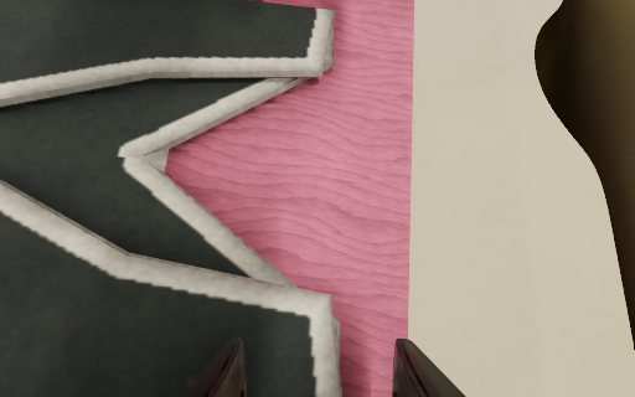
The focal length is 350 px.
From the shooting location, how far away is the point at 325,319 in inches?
4.35

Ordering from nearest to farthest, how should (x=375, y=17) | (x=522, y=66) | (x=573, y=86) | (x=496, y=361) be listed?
(x=375, y=17) → (x=496, y=361) → (x=522, y=66) → (x=573, y=86)

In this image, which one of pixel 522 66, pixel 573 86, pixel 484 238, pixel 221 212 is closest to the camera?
pixel 221 212

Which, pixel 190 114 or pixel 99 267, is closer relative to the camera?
pixel 99 267

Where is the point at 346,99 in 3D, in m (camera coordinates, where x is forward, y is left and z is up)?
(0.153, -0.013, 0.043)

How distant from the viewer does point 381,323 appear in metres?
0.12

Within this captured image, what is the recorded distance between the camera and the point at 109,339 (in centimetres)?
10.1

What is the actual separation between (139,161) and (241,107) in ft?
0.14

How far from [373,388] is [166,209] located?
9.2 centimetres

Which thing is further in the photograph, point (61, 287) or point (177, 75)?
point (177, 75)

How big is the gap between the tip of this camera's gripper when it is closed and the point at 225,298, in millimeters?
35

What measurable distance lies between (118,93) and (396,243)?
0.395 feet

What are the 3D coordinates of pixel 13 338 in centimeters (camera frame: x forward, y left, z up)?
(9.7, 8.5, -3.9)

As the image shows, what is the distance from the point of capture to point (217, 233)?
0.392 feet

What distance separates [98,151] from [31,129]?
0.081 ft

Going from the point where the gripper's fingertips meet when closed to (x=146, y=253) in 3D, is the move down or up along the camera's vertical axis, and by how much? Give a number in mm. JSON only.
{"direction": "up", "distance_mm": 25}

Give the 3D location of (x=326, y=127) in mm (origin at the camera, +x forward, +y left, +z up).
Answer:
(146, -4, 30)

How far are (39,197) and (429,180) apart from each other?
23.6cm

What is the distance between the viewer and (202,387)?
0.07 metres

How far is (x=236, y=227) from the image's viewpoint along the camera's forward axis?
0.13 meters

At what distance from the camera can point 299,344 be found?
0.11m

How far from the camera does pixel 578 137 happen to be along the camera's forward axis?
1.216 feet

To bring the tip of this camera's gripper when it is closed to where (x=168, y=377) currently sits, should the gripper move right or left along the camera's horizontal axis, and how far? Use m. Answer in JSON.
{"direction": "left", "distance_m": 0.042}

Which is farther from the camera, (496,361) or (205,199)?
(496,361)

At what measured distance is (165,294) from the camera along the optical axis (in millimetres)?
106

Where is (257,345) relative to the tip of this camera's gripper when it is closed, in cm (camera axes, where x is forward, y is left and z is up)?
(1.3, 1.8, -0.1)
